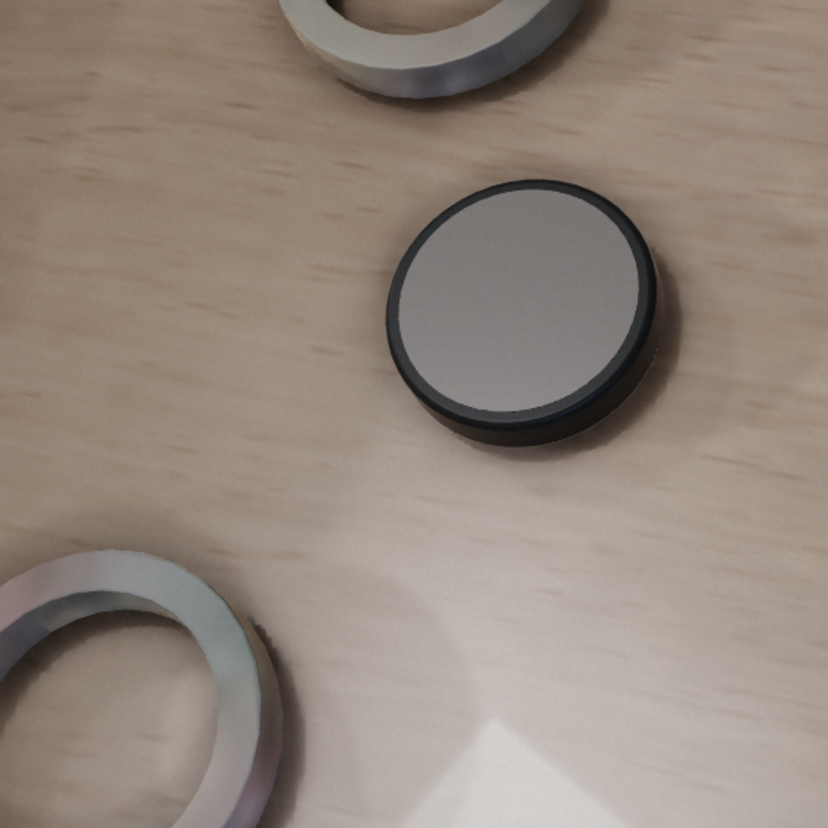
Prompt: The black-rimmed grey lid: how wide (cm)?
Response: About 4.9 centimeters

